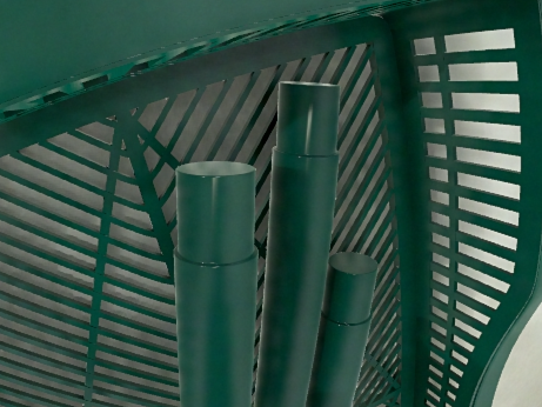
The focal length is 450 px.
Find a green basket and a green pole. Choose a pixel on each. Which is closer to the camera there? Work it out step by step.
Green basket: at (32, 62), depth ~ 6.1 cm
Green pole: at (223, 295), depth ~ 10.0 cm
Depths: 6.1 < 10.0
Closer: green basket
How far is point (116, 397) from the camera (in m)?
0.158
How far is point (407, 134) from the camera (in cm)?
15.5
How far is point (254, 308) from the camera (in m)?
0.108
